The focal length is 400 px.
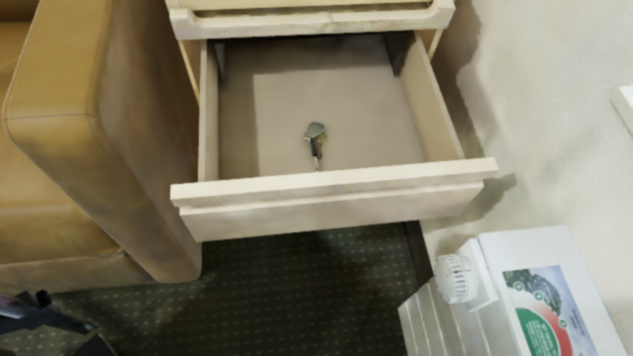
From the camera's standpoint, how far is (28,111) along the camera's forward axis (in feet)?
1.476

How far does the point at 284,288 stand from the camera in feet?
3.424

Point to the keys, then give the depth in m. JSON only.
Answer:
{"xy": [315, 138], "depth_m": 0.617}

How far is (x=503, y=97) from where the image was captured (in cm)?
62.9

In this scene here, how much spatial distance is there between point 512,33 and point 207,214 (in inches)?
20.07

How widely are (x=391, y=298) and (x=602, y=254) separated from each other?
638mm

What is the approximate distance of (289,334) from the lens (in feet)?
3.241

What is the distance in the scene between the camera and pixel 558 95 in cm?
51.2

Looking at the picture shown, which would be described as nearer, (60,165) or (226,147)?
(60,165)

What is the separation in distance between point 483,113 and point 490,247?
29.2 cm

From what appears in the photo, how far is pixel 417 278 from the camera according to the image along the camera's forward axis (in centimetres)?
106.9

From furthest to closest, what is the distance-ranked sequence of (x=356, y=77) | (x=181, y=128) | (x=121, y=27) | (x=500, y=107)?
(x=181, y=128) > (x=356, y=77) > (x=500, y=107) > (x=121, y=27)

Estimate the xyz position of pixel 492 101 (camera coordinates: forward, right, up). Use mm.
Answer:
(662, 292, 127)

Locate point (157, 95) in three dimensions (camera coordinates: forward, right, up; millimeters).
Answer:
(729, -290, 151)

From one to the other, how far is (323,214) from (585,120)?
0.334 m

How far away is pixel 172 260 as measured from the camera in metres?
0.832

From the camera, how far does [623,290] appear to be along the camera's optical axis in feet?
1.440

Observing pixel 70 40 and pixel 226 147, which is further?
pixel 226 147
